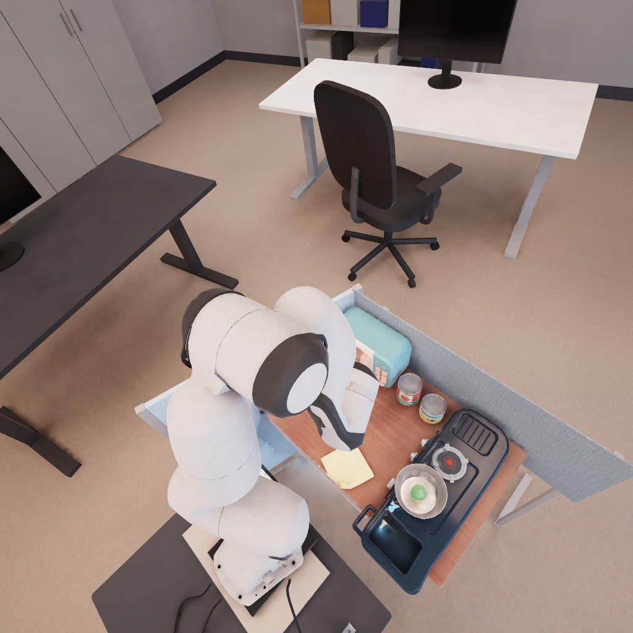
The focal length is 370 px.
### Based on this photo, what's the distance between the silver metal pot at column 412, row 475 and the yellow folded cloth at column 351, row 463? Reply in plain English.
Close to 16 cm.

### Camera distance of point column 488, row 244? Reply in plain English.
It's about 242 cm away.

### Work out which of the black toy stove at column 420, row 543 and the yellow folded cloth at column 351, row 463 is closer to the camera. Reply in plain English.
It's the black toy stove.

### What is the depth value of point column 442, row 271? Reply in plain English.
Estimated at 232 cm.

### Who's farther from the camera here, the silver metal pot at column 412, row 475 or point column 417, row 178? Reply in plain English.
Point column 417, row 178 lies farther out.

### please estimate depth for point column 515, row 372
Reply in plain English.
Somewhere near 187 cm.

